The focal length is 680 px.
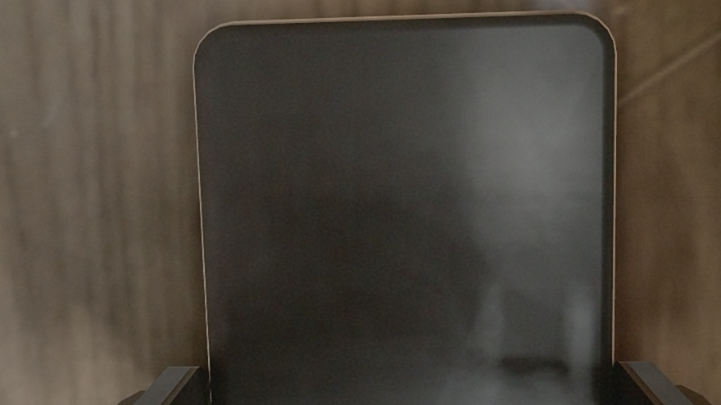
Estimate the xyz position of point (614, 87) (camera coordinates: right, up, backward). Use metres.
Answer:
(0.049, 0.022, -0.129)

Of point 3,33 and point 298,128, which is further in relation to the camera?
point 3,33

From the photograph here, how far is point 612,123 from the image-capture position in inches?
5.08

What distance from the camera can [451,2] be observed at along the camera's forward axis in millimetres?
144

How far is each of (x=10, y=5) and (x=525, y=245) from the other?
0.406 ft

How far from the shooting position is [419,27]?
12.9cm

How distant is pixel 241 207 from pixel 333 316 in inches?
1.13

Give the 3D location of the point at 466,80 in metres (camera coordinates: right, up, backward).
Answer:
(0.020, 0.024, -0.129)

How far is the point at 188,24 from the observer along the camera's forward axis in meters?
0.15

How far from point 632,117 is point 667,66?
13 mm

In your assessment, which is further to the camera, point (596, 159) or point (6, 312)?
point (6, 312)

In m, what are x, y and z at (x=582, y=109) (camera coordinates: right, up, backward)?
(0.043, 0.018, -0.128)

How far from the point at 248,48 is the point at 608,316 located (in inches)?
3.48

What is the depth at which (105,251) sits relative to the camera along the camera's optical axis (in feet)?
0.52

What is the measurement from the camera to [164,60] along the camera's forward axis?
151 millimetres

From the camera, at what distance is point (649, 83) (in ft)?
0.47

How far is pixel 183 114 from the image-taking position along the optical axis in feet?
0.50

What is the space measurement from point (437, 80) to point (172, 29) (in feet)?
0.20

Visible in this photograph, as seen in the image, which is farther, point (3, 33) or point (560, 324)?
point (3, 33)

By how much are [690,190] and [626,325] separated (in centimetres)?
3.3

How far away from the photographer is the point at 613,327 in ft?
0.44
